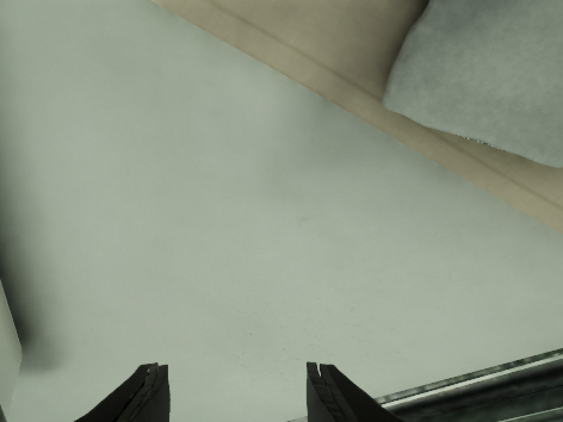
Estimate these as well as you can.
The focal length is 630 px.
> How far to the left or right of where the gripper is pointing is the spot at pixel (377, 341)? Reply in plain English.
Estimate: 0.058 m right.
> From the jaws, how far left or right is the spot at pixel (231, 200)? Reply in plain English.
Should be 0.001 m left.
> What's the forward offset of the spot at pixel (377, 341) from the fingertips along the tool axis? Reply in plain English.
0.075 m in the pointing direction.
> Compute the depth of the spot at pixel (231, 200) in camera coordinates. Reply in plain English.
It's about 0.220 m away.
